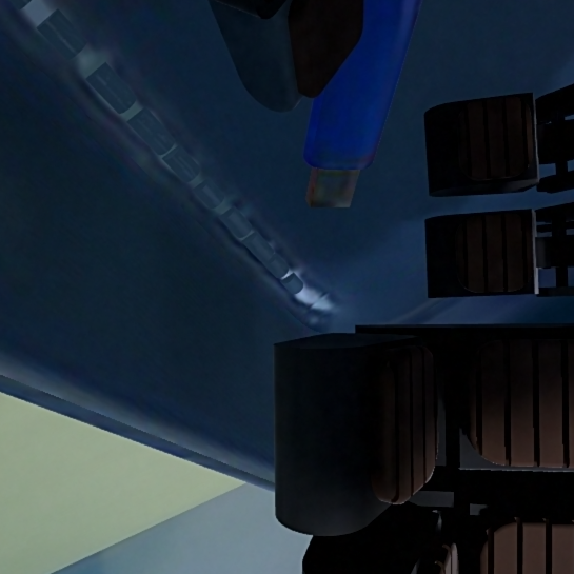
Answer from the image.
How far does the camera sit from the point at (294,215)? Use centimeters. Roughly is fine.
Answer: 13 cm
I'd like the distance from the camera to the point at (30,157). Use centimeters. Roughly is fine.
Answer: 8 cm
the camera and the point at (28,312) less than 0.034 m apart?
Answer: no
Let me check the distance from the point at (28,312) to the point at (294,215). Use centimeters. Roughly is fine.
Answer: 8 cm
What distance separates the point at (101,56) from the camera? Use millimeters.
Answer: 93 mm
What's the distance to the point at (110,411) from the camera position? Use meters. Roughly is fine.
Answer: 0.07 m
